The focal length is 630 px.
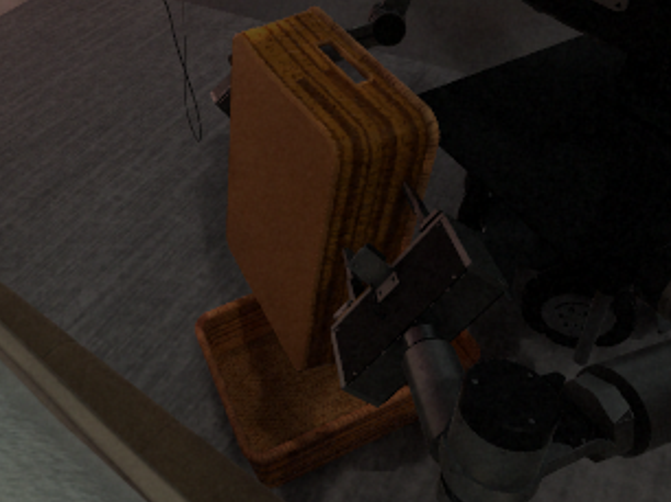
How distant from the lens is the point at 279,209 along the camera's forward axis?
76.4 centimetres

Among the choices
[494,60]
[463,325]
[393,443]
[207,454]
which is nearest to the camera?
[463,325]

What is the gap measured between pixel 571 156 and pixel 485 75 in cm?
26.0

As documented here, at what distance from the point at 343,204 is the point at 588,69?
743 mm

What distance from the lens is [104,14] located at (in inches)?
86.20

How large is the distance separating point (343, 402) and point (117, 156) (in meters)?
0.92

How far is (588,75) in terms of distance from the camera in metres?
1.15

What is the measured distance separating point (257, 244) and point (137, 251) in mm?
605

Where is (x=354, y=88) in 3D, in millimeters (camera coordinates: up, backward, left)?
(177, -661, -18)

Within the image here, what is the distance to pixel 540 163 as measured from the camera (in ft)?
3.27

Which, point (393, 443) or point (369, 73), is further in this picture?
point (393, 443)

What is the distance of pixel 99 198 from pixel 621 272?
1.16 m

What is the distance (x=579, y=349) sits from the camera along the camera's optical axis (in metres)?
0.95

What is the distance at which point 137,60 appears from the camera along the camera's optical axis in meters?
1.94

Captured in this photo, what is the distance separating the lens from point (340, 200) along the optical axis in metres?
0.65

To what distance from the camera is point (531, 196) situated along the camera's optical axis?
0.95 metres

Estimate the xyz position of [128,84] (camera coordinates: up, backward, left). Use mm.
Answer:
(522, -1845, 648)

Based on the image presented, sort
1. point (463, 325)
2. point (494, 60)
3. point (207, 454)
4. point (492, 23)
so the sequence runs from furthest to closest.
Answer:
point (492, 23)
point (494, 60)
point (207, 454)
point (463, 325)

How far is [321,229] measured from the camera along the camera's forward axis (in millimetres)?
672

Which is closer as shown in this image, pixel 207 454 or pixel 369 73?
pixel 369 73

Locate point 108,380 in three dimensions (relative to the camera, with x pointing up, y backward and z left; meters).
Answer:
(-0.176, -0.873, 0.319)

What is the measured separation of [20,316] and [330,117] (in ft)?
2.06

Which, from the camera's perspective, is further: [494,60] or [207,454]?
[494,60]
